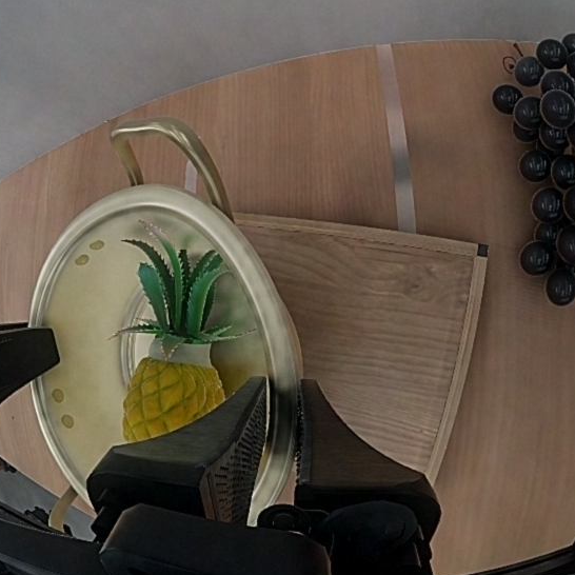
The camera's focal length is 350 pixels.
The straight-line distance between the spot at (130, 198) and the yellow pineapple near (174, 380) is eight centimetres.
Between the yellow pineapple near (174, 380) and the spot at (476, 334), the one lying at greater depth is the spot at (476, 334).
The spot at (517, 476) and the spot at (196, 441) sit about twenty-two centimetres from each other.
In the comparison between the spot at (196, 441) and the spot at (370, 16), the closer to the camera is the spot at (196, 441).
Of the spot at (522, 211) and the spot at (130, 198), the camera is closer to the spot at (130, 198).
